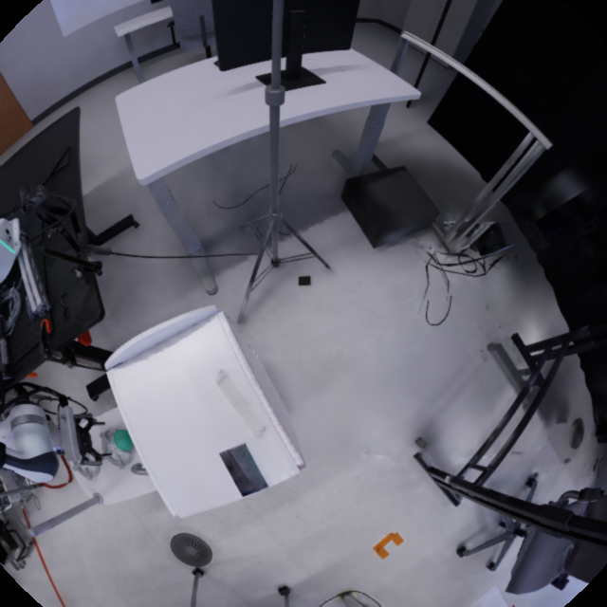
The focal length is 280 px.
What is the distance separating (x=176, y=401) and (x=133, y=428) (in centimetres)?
10.3

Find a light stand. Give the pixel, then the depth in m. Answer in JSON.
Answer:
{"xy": [275, 89], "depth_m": 0.490}

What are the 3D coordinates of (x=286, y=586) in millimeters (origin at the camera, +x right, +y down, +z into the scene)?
(-83, 1421, 858)

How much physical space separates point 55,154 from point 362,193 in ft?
4.841

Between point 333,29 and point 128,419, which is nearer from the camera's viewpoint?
point 128,419

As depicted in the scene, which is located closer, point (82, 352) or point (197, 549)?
point (82, 352)

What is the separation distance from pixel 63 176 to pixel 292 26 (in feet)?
3.073

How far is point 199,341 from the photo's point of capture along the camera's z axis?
0.438 meters

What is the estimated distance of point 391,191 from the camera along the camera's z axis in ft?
4.525

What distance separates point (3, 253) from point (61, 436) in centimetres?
51.3

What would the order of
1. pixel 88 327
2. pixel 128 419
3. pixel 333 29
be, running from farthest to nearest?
pixel 333 29 > pixel 88 327 > pixel 128 419

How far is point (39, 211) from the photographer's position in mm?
331

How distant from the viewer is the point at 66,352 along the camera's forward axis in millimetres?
505

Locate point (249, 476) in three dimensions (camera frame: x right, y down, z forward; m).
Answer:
(-0.086, 0.278, 0.377)

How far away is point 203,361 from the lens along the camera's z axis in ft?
1.408

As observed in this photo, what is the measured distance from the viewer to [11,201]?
23.14 inches

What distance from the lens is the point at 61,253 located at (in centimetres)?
37.2

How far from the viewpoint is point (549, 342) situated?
1027mm
